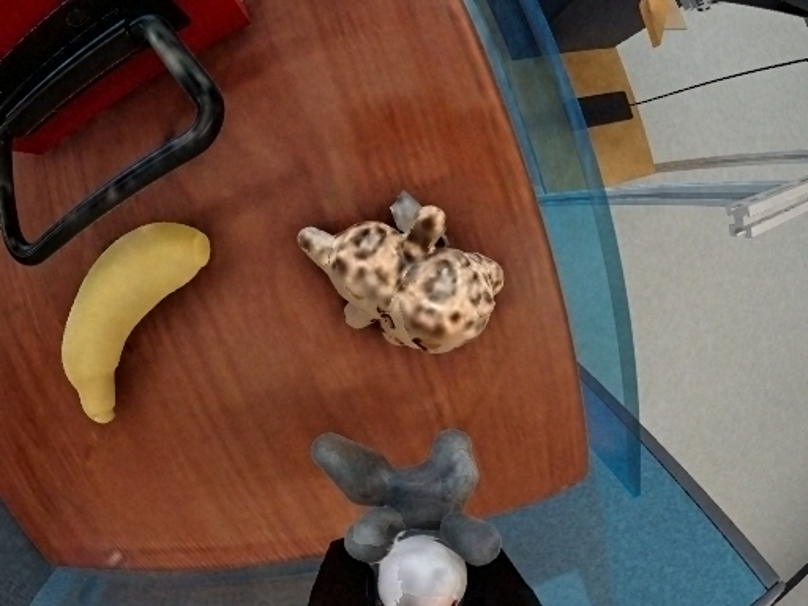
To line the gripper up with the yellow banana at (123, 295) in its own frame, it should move 9.8cm to the left and 8.3cm up.
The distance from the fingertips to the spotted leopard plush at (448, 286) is 8.7cm.
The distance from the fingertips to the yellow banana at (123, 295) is 12.9cm.
